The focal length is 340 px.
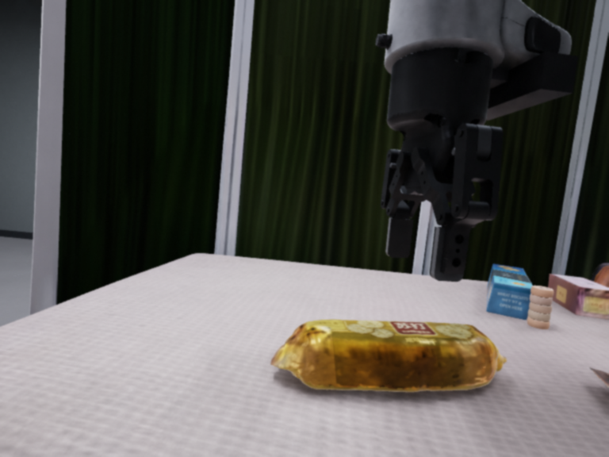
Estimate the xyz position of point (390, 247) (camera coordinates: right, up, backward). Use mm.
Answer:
(82, -18, -323)

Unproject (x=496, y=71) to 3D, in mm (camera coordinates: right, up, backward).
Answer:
(151, 123, -265)

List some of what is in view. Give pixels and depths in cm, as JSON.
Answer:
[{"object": "golden snack packet", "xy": [450, 363], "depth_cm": 26.6}, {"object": "blue cookie box", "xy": [511, 289], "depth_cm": 48.7}]

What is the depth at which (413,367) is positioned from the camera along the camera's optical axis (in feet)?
0.853

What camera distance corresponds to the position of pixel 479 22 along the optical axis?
0.740 feet

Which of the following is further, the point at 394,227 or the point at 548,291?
the point at 548,291

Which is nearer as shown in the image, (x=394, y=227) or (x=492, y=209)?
(x=492, y=209)

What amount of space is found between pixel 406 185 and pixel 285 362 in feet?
0.580

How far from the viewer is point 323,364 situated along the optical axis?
0.253m

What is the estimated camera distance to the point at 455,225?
0.737 ft

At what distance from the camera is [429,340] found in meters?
0.269

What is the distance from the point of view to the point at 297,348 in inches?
10.21

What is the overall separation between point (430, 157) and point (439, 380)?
0.174 meters

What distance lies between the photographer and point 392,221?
0.321 meters

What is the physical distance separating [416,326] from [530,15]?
250mm

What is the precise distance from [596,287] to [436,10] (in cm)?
53.2

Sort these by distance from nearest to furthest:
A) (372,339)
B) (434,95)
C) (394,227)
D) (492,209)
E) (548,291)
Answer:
1. (492,209)
2. (434,95)
3. (372,339)
4. (394,227)
5. (548,291)

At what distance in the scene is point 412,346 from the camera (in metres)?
0.261
